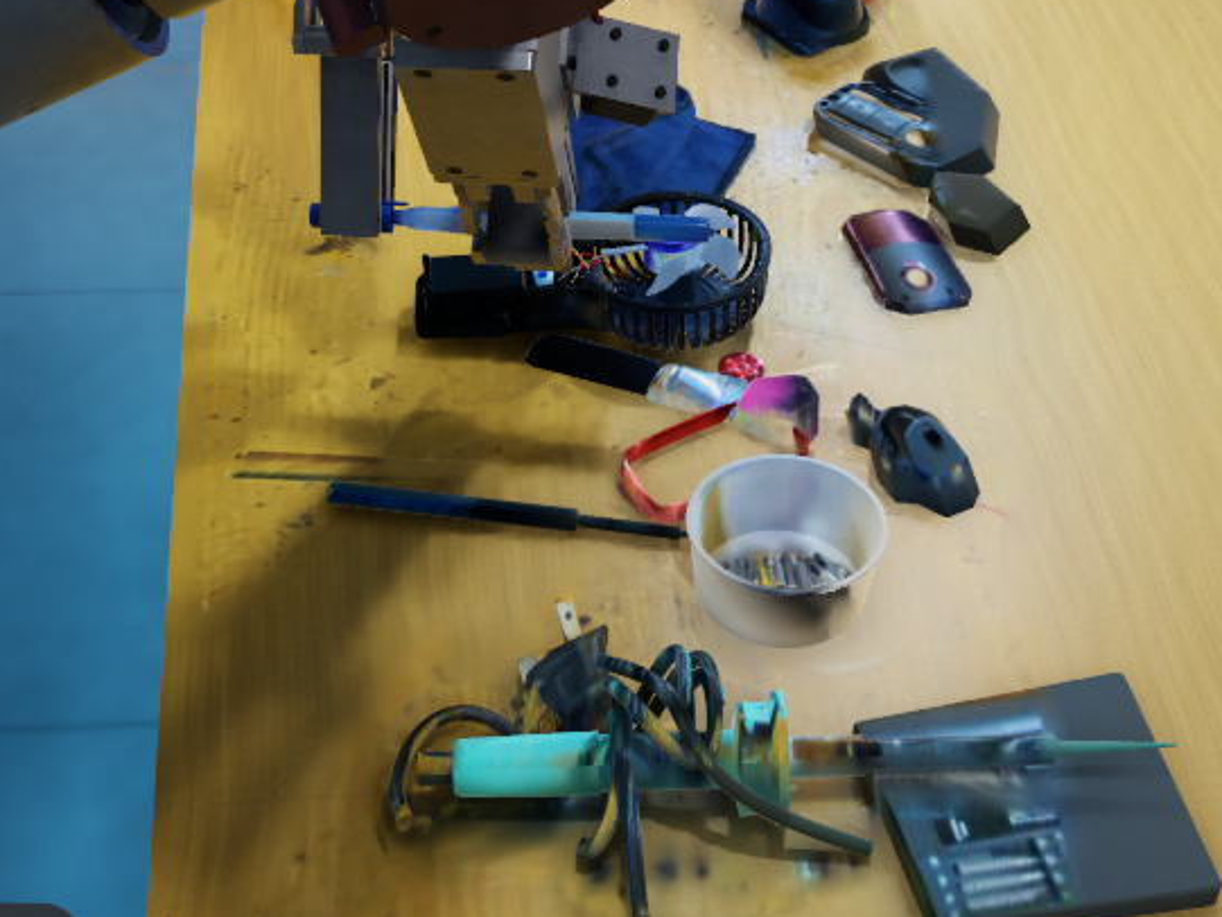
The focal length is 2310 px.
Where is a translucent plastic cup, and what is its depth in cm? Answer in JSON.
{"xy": [845, 513], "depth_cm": 80.5}
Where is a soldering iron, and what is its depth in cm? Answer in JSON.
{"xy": [561, 708], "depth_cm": 73.5}
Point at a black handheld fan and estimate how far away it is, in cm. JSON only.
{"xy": [683, 303], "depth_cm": 87.1}
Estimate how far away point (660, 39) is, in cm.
72.2
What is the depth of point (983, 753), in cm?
72.0
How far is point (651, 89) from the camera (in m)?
0.717
